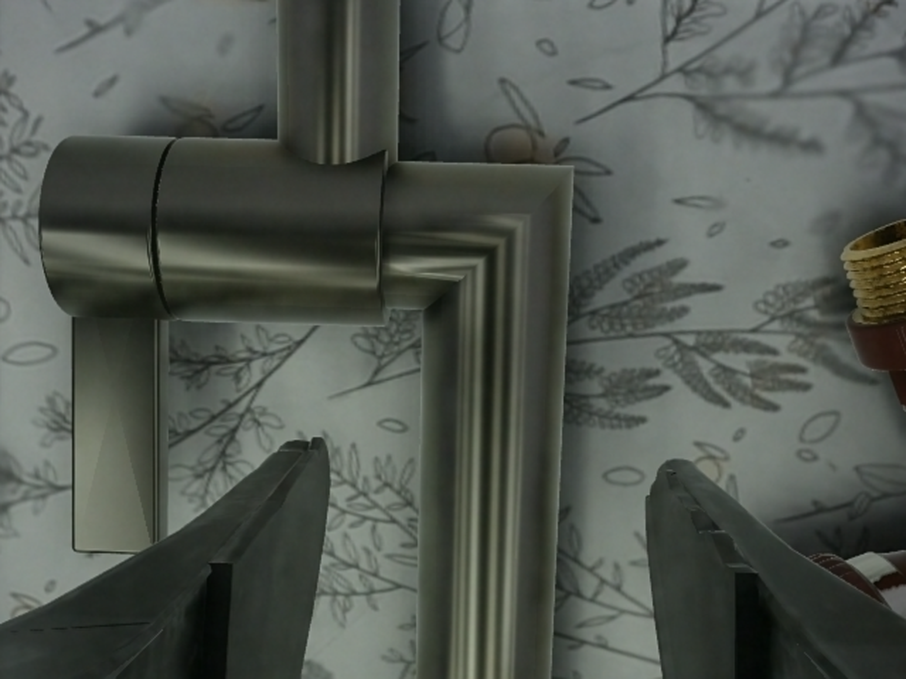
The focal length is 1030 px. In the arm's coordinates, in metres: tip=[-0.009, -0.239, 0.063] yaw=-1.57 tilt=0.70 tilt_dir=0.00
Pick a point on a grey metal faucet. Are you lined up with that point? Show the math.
Grey metal faucet: pixel (331, 159)
Spot straight below the gripper: (493, 385)
Error right in the picture ≈ -0.029 m
Error up in the picture ≈ 0.038 m
Picture right, in the arm's axes = (cos(yaw), sin(yaw)) = (cos(-1.57), sin(-1.57)) = (0.001, -1.000)
Picture up, in the arm's axes = (-sin(yaw), cos(yaw)) = (1.000, 0.001)
Move = error right * picture right + error up * picture up = -0.029 * (0.001, -1.000) + 0.038 * (1.000, 0.001) = (0.038, 0.029) m
Target = tip + move = (-0.009, -0.239) + (0.038, 0.029) = (0.029, -0.210) m
Length of the move = sqrt(0.038^2 + 0.029^2) = 0.048 m
Lined up (within 0.02 m)? 0.048 >= 0.02, so no
